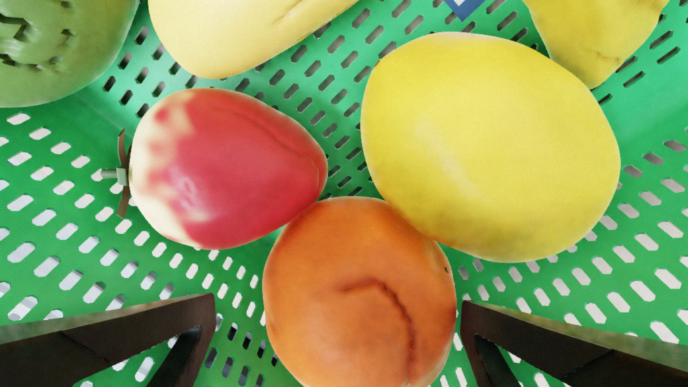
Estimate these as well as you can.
To line up with pixel 367,41, the gripper must shift right.
The horizontal offset in the image from the tool tip to pixel 351,20 is 5 mm to the right.
The gripper-frame move from the fingertips to pixel 666,19 is 111 mm to the right, 97 mm up and 20 mm forward.
In the gripper's forward direction, the gap from the tips to pixel 351,20 measures 21 mm.
Counting only the direction the gripper points, pixel 367,41 is ahead of the jaw tips by 29 mm.
Per the wrist feed, pointing the jaws at pixel 351,20 needs a move up.
